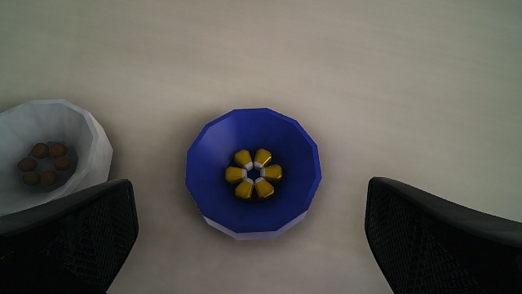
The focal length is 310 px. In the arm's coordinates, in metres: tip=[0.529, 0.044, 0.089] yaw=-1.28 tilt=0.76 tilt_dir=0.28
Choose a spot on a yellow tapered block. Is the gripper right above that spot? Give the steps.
Yellow tapered block: pixel (260, 158)
Where the gripper would land: (252, 218)
Error right in the image: about 0.003 m
Error up in the image: about 0.030 m
Image right, in the arm's axes = (cos(yaw), sin(yaw)) = (cos(-1.28), sin(-1.28)) = (0.287, -0.958)
Image up, in the arm's axes = (-sin(yaw), cos(yaw)) = (0.958, 0.287)
Move = error right * image right + error up * image up = 0.003 * (0.287, -0.958) + 0.030 * (0.958, 0.287) = (0.030, 0.006) m
New position = tip + move = (0.529, 0.044) + (0.030, 0.006) = (0.559, 0.050) m
Length of the move = sqrt(0.030^2 + 0.006^2) = 0.031 m
Lined up (within 0.02 m)? 0.031 >= 0.02, so no
